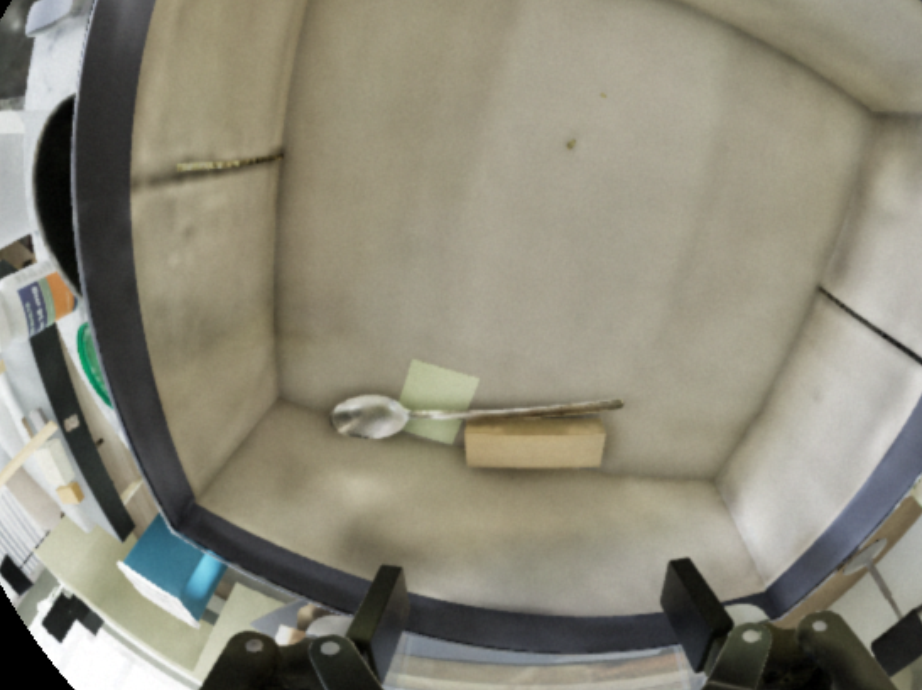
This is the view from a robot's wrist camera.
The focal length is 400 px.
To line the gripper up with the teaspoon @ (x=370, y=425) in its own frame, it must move 2.1 cm up.
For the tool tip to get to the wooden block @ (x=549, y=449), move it 1.1 cm to the right, 1.3 cm up and 8.9 cm forward.
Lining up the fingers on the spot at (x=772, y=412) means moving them 15.0 cm to the right and 2.6 cm up.
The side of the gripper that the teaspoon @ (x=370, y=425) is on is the left.
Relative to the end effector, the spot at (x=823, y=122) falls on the right.
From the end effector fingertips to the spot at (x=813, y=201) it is 21.7 cm.
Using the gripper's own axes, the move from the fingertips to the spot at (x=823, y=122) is 15.4 cm to the right, 18.8 cm up and 3.5 cm forward.
